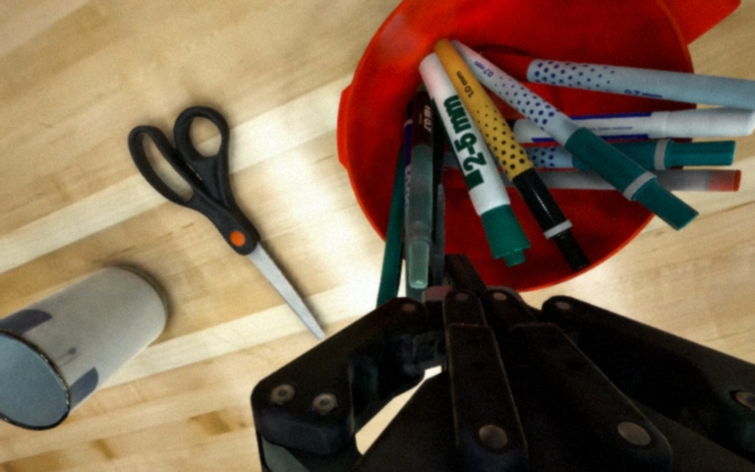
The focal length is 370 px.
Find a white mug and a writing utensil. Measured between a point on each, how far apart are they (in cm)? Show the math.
White mug: at (44, 352), depth ≈ 21.1 cm
Writing utensil: at (421, 116), depth ≈ 19.5 cm
Offset across the image ≈ 24.7 cm
Depth offset = 21.1 − 19.5 = 1.6 cm
Total distance = √(offset across the image² + depth offset²) = √(24.7² + 1.6²) = 24.8 cm
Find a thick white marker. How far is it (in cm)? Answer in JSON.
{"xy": [461, 124], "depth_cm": 18.9}
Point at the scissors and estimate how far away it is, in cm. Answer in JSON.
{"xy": [221, 214], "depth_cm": 25.9}
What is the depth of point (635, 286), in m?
0.25
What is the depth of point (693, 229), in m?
0.23
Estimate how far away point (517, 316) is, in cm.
11.1
